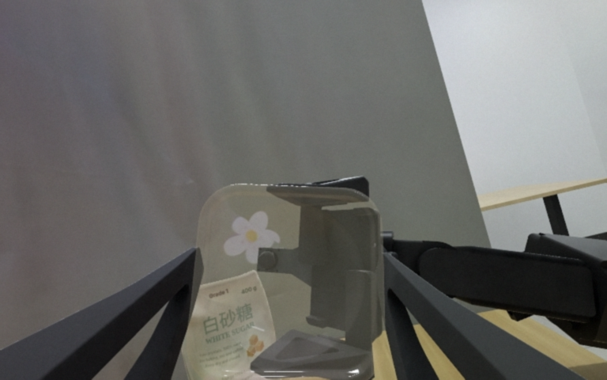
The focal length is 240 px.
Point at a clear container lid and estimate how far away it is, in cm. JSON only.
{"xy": [258, 274], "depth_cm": 11.4}
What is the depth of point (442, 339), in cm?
6.4
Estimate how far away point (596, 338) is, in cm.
22.0
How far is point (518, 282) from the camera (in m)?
0.23
